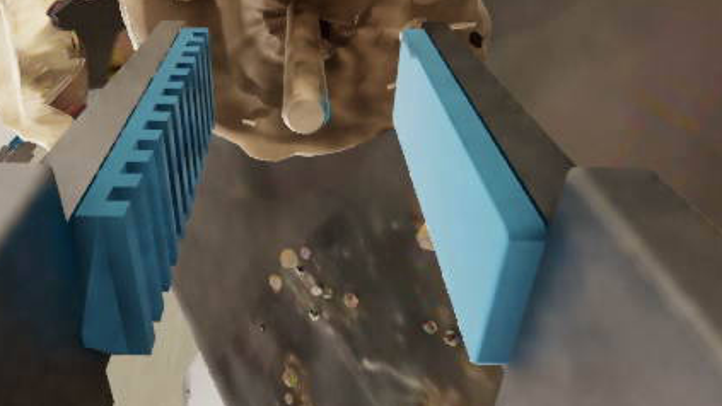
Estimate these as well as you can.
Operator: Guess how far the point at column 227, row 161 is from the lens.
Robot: 27.5cm
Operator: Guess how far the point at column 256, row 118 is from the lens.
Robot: 13.1cm
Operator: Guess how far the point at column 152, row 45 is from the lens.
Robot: 6.9cm
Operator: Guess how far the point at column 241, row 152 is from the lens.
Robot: 26.3cm
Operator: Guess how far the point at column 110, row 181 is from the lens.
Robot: 4.3cm
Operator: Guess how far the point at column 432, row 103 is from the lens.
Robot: 6.4cm
